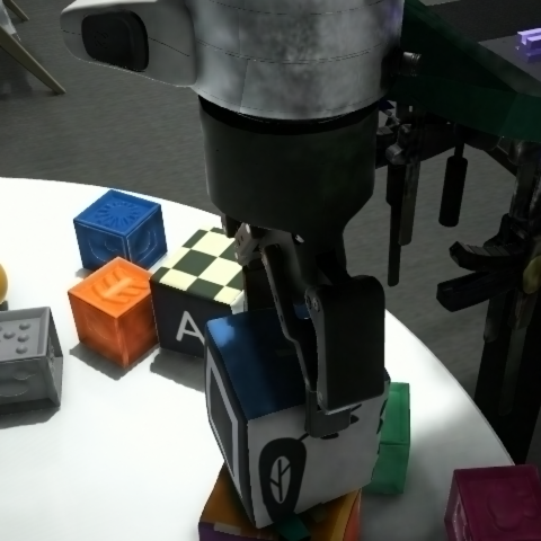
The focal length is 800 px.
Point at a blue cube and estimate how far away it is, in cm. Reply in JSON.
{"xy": [112, 223], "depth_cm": 68.3}
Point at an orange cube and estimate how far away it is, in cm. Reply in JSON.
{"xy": [102, 316], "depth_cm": 60.5}
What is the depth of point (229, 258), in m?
0.606
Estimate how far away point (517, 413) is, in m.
1.051
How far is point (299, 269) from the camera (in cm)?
34.0
